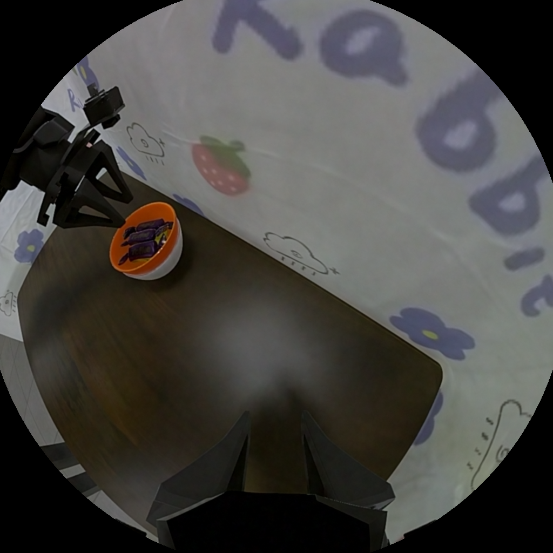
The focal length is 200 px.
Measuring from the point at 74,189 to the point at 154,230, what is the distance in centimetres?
13.9

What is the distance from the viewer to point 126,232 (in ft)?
0.79

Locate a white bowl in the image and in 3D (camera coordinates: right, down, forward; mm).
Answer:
(169, 264), at (-146, -17, 249)

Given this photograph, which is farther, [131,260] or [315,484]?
[131,260]

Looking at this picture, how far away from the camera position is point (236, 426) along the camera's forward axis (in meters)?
0.08

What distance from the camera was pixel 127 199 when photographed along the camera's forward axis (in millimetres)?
190

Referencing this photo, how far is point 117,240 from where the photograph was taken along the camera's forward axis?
0.24 meters

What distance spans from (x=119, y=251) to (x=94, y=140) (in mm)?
170

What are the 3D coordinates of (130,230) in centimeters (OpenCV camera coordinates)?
(-22.1, -7.0, 24.4)

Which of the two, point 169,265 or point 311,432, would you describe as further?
point 169,265

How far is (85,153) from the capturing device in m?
0.10

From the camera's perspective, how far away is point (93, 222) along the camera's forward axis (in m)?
0.15

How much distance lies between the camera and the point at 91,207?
0.412 ft

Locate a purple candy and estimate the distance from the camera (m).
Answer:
(137,236), 0.235 m

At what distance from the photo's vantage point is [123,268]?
0.23 m

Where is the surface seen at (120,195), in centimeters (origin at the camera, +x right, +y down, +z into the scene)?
(-19.3, -10.0, 18.1)

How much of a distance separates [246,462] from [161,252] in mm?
229

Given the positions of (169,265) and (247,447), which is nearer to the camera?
(247,447)

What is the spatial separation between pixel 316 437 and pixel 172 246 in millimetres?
252
